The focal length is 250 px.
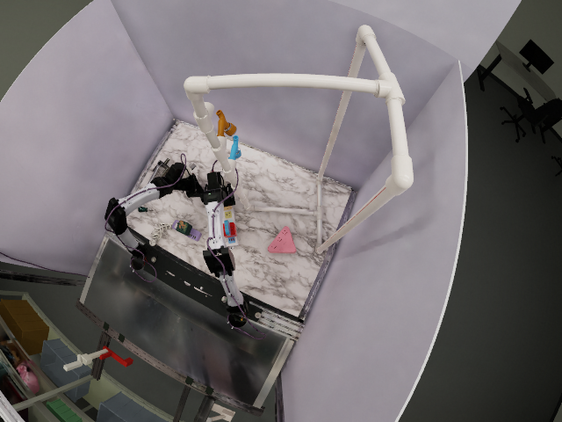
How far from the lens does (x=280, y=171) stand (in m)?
1.300

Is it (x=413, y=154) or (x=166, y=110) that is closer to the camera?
(x=413, y=154)

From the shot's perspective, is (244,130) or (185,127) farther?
(185,127)

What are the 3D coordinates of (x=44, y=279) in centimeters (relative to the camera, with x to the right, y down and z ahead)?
(-117.0, 33.7, 77.9)

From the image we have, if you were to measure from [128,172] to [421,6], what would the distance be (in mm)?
1479

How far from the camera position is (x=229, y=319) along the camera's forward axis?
110.4 cm

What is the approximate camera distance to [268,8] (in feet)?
1.656

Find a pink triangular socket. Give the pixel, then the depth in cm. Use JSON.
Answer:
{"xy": [277, 246], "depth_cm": 116.0}

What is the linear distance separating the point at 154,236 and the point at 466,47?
4.689 feet

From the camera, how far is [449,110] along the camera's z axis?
41.3 cm

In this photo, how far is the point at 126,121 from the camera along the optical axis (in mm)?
1034

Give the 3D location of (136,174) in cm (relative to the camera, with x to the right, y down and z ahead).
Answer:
(-86.4, -21.8, 128.6)

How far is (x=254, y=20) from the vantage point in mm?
562

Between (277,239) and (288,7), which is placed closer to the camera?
(288,7)

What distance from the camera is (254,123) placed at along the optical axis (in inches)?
43.97

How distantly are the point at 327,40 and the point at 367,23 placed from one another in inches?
5.16

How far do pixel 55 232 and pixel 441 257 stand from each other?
1.398 meters

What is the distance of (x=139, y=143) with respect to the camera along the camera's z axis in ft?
3.942
